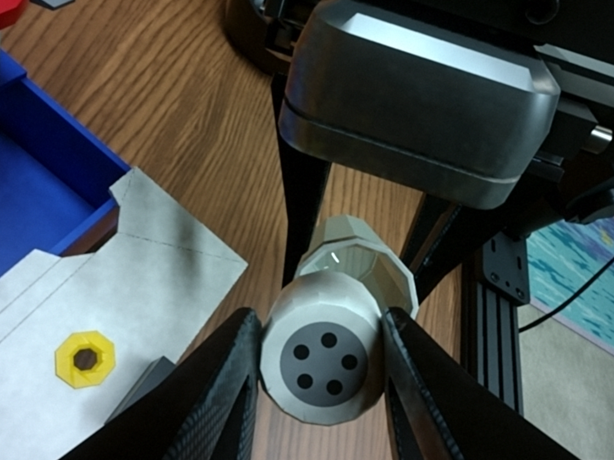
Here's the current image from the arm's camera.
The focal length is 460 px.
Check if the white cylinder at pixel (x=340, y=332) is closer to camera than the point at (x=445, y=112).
no
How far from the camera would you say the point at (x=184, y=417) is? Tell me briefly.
About 62 millimetres from the camera.
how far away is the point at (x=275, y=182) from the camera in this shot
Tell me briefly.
Roughly 370 millimetres.
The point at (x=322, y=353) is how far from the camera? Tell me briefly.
About 98 millimetres from the camera.
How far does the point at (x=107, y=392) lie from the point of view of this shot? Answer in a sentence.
It's roughly 190 millimetres from the lens.
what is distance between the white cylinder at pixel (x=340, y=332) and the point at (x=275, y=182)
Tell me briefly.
280 millimetres
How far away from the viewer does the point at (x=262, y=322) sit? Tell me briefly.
315 millimetres, roughly.
